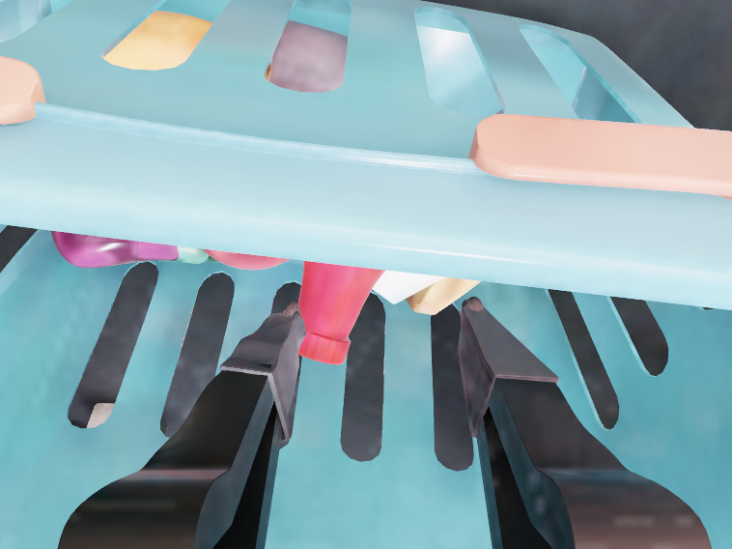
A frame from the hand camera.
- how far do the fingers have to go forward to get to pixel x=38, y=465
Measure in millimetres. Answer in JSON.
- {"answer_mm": 15}
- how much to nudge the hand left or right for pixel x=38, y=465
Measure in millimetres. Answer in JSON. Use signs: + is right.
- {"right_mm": -113}
